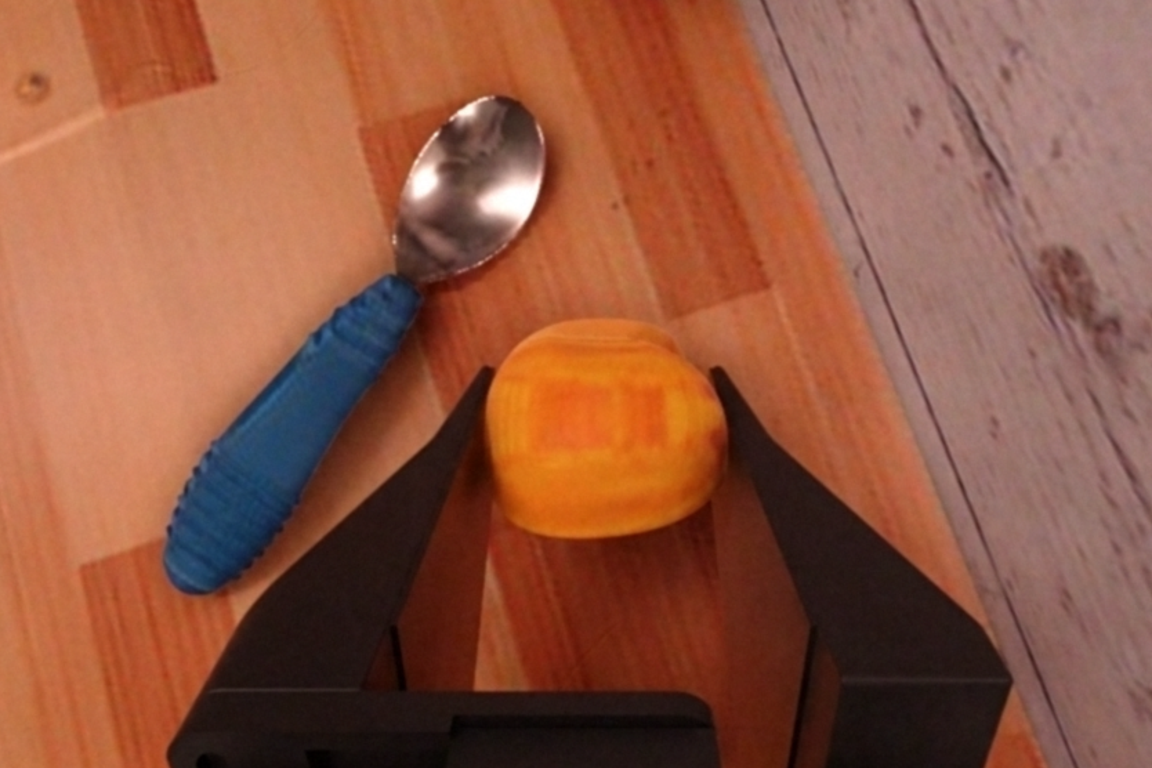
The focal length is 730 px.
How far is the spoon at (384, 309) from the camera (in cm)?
17.2
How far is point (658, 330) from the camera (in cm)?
15.4
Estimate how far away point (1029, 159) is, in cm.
11.9
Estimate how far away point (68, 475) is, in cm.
17.5
